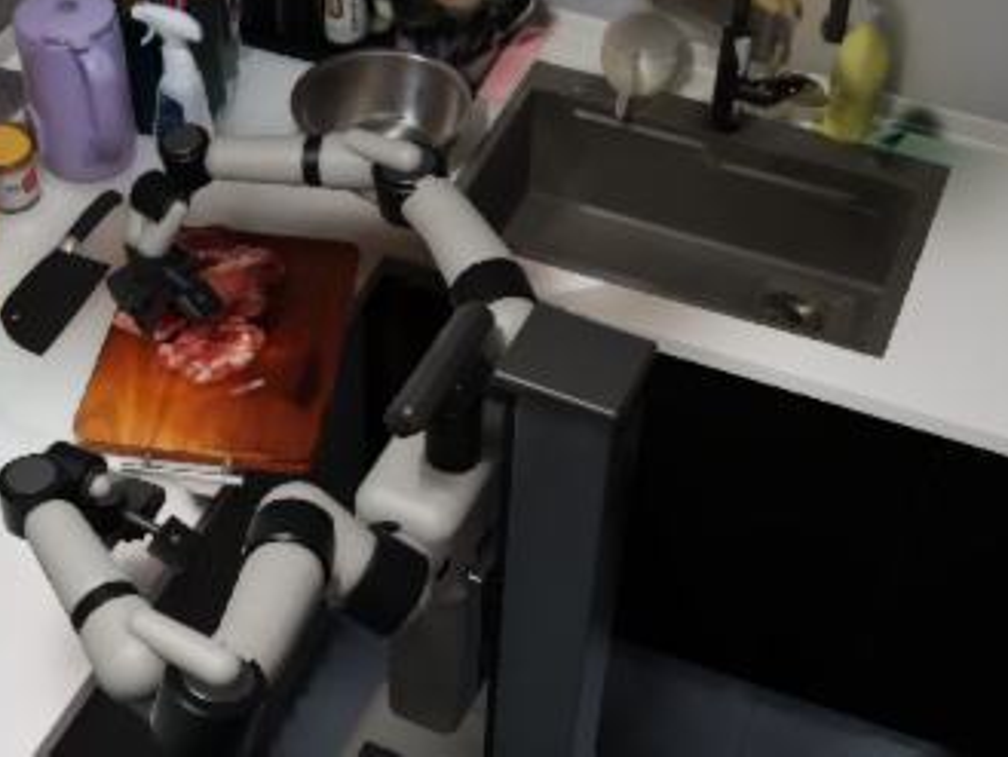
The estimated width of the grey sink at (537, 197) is 0.25 m.
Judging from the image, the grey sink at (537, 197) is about 0.65 m long.
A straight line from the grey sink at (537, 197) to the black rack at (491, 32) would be 0.28 m long.
